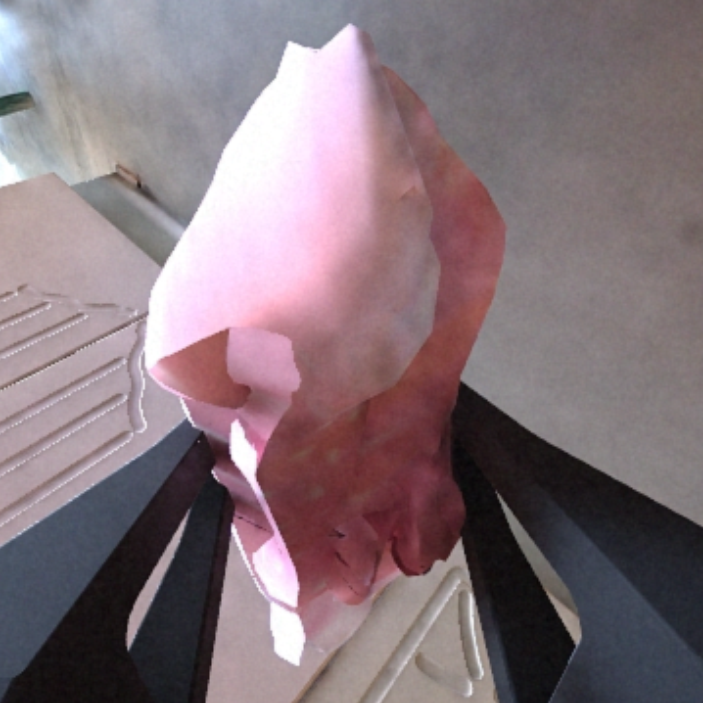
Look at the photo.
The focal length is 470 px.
Which one's further back, pixel x=204, y=380 or pixel x=36, y=284? -> pixel x=36, y=284
Need depth of pixel x=71, y=65 from the camera. In centimeters, please. Round it. Leave out the unit. -> 75
Quick sanity check: pixel x=641, y=416 more than 76cm out from the camera? -> No.
40cm — is pixel x=38, y=44 closer than that to the camera? -> No.
